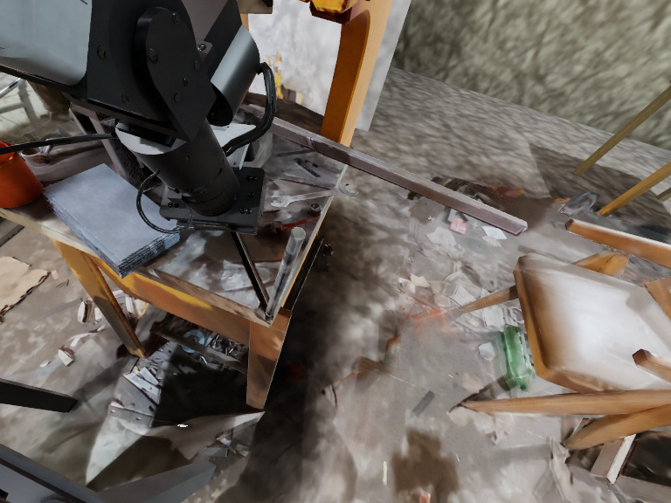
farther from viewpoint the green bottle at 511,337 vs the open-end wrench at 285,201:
The green bottle.
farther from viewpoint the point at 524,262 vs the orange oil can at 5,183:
The point at 524,262.
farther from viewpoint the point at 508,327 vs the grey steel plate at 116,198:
The point at 508,327.
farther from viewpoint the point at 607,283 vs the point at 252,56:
The point at 607,283.
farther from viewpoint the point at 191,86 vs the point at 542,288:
The point at 542,288.
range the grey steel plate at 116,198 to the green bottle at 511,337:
1.588m.
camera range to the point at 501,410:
1.061m.
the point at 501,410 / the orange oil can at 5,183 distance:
1.487m.
